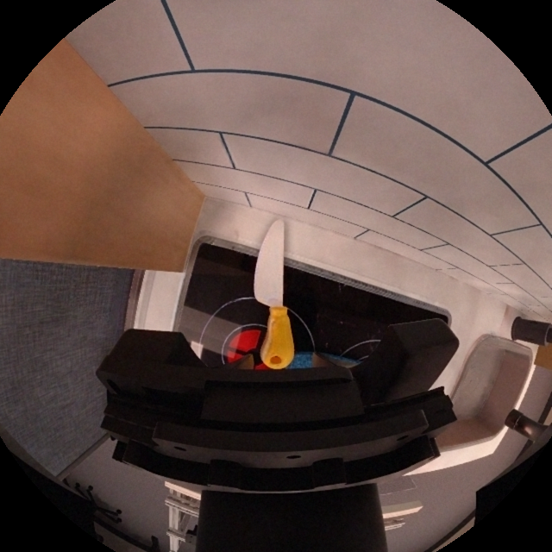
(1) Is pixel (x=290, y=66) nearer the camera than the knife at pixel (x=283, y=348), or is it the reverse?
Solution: pixel (x=290, y=66)
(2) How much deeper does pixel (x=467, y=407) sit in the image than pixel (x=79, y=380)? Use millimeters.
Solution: Close to 59 mm.
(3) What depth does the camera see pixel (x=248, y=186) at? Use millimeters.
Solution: Roughly 144 mm.
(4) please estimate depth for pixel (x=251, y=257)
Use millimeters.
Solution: I'd estimate 188 mm.
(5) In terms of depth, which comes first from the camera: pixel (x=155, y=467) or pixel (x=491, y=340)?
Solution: Should be pixel (x=155, y=467).
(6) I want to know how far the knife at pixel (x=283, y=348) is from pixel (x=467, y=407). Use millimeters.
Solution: Looks like 401 mm.
